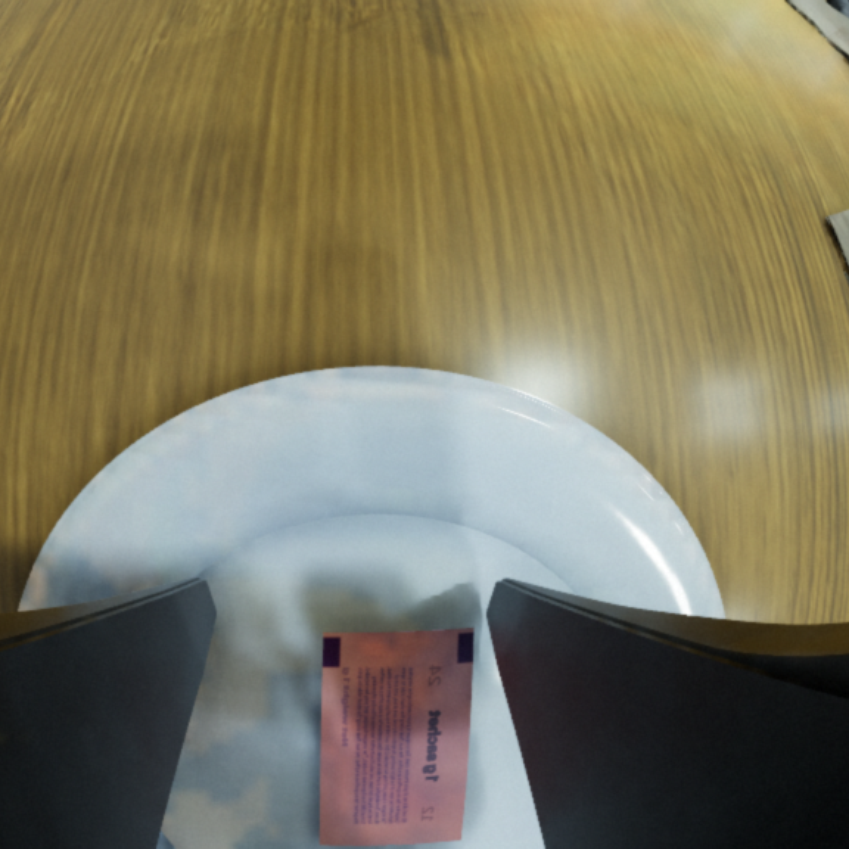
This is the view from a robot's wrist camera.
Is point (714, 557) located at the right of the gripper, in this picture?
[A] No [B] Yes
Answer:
B
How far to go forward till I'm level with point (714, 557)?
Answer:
0.8 cm
